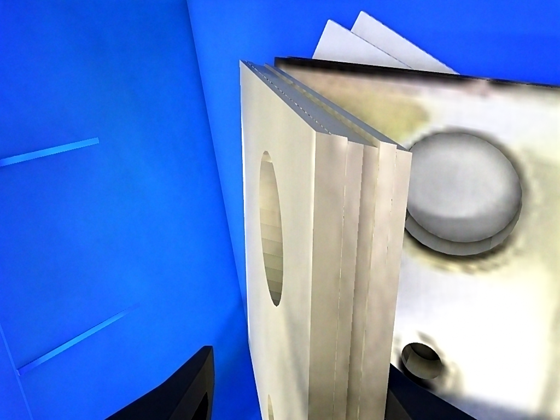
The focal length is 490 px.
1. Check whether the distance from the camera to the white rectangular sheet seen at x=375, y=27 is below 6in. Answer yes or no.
no
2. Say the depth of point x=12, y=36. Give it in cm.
21.7cm from the camera.
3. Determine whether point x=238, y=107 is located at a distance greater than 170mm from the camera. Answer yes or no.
yes
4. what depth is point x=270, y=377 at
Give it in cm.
Looks like 20.2cm.
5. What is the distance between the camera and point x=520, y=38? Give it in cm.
Approximately 20.0cm.
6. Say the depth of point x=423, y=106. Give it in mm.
Looks like 206mm.
